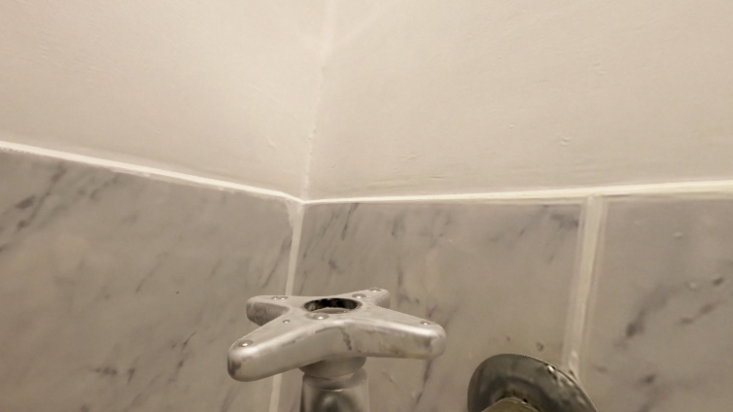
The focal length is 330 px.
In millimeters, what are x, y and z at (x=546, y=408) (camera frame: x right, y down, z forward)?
(70, 80, 121)

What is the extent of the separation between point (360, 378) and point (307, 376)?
0.040 feet

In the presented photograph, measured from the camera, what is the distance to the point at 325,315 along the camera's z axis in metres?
0.065

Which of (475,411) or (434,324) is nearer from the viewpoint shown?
(434,324)

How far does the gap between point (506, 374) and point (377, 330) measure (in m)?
0.105

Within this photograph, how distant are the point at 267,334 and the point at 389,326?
0.023 m

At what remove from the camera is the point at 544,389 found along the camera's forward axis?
0.123m

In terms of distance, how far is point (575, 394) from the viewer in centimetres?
11.7

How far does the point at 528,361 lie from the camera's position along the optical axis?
0.429ft

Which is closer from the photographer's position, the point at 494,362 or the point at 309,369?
the point at 309,369

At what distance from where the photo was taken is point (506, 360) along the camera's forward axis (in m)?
0.138

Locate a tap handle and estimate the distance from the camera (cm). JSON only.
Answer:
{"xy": [330, 326], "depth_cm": 6.3}

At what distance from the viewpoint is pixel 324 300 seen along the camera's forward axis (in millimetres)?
80

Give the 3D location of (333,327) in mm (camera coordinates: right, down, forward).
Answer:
(-6, 25, 63)

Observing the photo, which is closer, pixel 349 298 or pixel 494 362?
pixel 349 298

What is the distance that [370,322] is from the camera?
63 mm

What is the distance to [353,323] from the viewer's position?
0.064m
